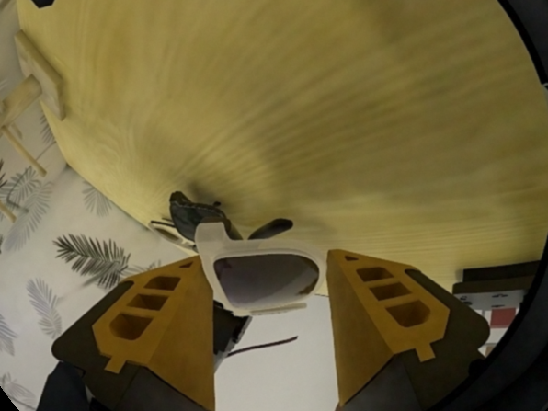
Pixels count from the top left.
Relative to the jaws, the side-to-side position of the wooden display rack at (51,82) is 20cm to the left.
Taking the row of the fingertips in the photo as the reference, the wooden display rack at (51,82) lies above it.
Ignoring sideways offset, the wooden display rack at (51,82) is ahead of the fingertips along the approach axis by 11cm.
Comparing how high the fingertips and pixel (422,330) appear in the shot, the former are higher.
